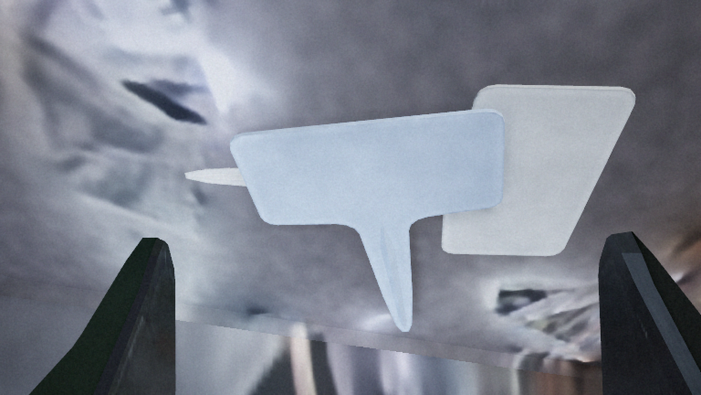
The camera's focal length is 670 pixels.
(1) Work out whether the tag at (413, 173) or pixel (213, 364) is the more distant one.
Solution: Pixel (213, 364).
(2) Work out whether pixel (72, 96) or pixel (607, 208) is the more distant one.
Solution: Pixel (607, 208).
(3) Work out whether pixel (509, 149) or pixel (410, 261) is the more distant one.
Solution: Pixel (410, 261).
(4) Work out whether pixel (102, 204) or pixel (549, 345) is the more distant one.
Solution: Pixel (549, 345).
